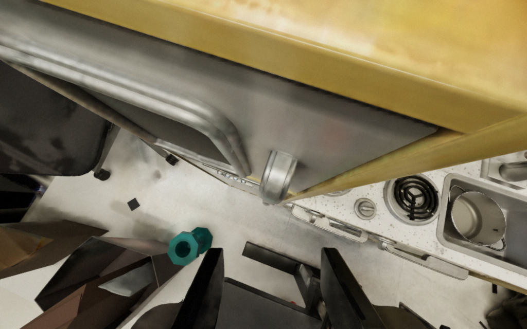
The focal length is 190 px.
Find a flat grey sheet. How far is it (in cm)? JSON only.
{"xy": [120, 287], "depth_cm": 58.0}
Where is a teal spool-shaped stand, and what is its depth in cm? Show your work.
Position in the image: (177, 253)
Opposite edges: (180, 232), (199, 256)
Size in the image = sqrt((199 - 180)^2 + (256 - 232)^2) = 31 px
Actual size ≈ 12.8 cm
Distance from the camera = focal length * actual size / size in the image = 190 * 12.8 / 31 = 78.5 cm
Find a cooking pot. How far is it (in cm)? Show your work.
Position in the image: (477, 224)
Opposite edges: (470, 242), (485, 194)
Size in the image = sqrt((485 - 470)^2 + (242 - 194)^2) = 50 px
Actual size ≈ 12.8 cm
Distance from the camera = focal length * actual size / size in the image = 190 * 12.8 / 50 = 48.6 cm
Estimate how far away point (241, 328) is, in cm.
28.6
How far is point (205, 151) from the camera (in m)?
0.215
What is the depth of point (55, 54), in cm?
9.2
